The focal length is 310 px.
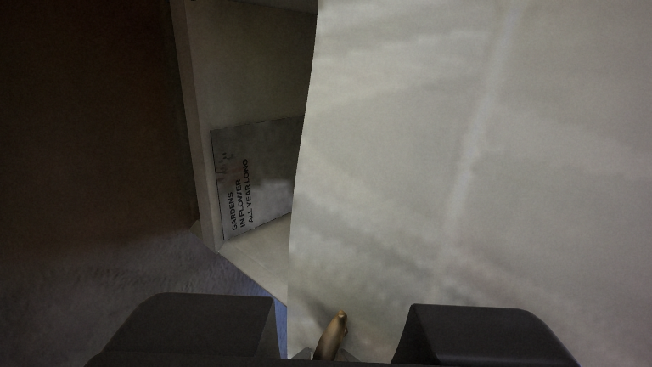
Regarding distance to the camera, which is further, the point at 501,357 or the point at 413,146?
the point at 413,146

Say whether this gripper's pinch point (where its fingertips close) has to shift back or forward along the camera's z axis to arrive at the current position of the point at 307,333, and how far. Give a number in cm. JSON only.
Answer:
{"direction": "forward", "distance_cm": 1.9}

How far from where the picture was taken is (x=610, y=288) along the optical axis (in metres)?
0.077

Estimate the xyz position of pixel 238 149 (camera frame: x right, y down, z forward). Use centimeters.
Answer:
(-15.7, -6.1, 55.3)

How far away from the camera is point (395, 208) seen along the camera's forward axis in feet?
0.375

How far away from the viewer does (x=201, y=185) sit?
55.0 centimetres

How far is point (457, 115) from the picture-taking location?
3.87 inches

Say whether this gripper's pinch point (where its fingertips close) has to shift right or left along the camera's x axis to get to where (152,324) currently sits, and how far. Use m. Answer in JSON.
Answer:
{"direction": "left", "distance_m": 0.021}

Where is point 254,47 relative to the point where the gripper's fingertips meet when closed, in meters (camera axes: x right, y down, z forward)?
(-0.120, -0.310, 0.383)

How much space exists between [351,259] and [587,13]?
0.107m

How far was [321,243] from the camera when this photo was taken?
14.2 centimetres

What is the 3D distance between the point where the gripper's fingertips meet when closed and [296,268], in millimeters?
42

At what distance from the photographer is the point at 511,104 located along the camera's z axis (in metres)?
0.089

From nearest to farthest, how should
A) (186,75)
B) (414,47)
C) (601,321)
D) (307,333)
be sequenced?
(601,321) → (414,47) → (307,333) → (186,75)

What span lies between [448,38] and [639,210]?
68 millimetres

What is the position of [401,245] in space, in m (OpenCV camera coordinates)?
(0.028, 0.023, 0.114)

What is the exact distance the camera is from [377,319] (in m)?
0.128

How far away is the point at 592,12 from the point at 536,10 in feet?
0.040

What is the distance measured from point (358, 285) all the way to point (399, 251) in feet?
0.091

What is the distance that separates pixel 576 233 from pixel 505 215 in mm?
16

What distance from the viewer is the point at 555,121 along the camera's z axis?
8.2cm

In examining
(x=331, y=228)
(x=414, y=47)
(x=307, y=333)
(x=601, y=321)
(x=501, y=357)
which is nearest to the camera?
(x=501, y=357)

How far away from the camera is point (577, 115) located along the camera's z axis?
79 mm

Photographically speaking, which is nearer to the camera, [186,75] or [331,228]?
[331,228]

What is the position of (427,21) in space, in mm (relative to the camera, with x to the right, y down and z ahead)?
(33, -53, 102)

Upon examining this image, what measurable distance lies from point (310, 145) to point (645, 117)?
10.7cm
